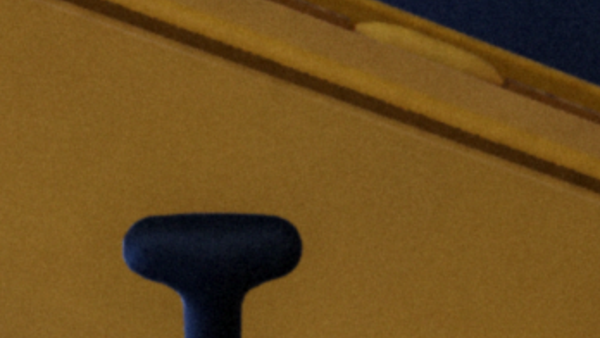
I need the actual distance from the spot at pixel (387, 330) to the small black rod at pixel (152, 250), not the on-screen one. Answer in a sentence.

The spot at pixel (387, 330) and the small black rod at pixel (152, 250) sit about 89 mm from each other.

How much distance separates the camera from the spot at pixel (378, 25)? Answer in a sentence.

The spot at pixel (378, 25) lies at roughly 170 mm from the camera.

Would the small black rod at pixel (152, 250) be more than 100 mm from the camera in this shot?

No.

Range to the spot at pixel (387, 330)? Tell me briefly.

The depth of the spot at pixel (387, 330) is 143 mm.

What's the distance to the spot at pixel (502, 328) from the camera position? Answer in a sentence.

Along the camera's viewing axis, the spot at pixel (502, 328) is 147 mm out.

